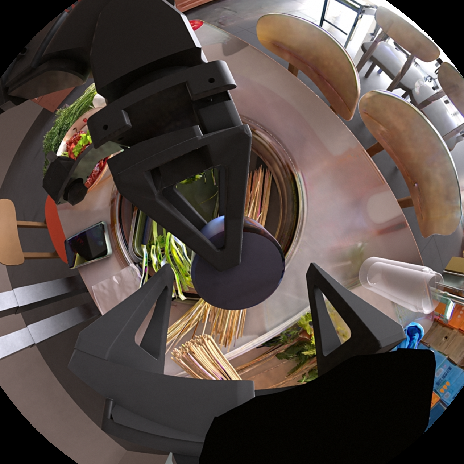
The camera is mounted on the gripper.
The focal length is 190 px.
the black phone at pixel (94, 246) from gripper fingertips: 386 mm
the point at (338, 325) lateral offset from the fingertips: right 171 mm
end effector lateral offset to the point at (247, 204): right 21 mm
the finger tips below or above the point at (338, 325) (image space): above
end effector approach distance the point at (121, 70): 11 mm
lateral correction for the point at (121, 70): left
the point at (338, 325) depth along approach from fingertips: 23 mm
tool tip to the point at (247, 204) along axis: 201 mm
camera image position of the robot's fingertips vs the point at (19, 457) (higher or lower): higher
